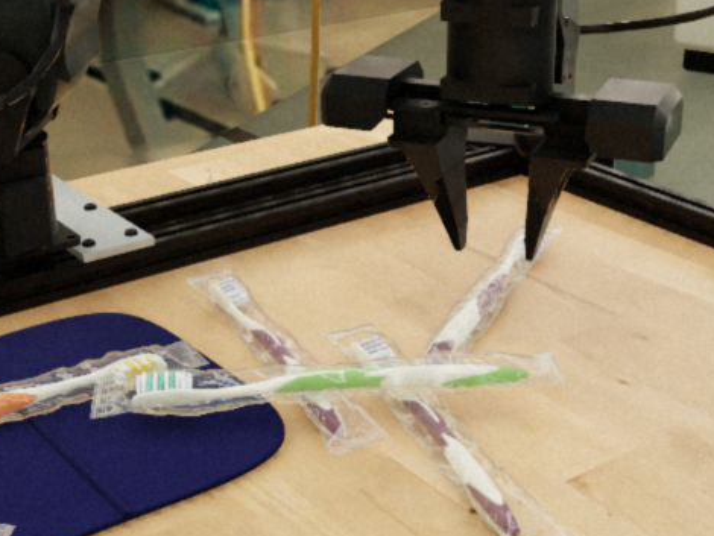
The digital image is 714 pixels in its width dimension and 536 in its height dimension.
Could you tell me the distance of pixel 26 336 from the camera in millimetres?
732

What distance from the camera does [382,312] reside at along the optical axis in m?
0.761

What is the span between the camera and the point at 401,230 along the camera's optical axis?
87.5cm

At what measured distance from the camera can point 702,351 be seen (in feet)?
2.326

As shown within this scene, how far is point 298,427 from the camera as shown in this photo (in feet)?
2.115

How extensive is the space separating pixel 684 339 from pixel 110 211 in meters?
0.352

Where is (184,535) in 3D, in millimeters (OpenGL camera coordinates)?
(-70, -109, -565)

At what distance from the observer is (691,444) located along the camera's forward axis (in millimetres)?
623

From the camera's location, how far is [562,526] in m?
0.565

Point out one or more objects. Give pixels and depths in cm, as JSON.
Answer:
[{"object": "orange toothbrush", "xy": [14, 406], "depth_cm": 63.9}, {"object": "purple toothbrush", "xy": [266, 333], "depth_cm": 70.0}, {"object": "green toothbrush", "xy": [163, 392], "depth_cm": 62.8}]

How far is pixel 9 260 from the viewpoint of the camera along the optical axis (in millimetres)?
755

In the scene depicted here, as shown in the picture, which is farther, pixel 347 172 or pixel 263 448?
pixel 347 172

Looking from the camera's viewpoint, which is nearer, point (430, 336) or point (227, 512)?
point (227, 512)

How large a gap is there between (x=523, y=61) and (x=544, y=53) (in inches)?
0.55

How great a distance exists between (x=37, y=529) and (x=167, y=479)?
0.199 feet

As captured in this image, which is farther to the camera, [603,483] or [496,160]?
[496,160]

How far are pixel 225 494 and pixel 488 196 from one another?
394mm

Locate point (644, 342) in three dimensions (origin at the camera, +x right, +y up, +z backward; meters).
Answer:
(0.151, -0.039, -0.720)
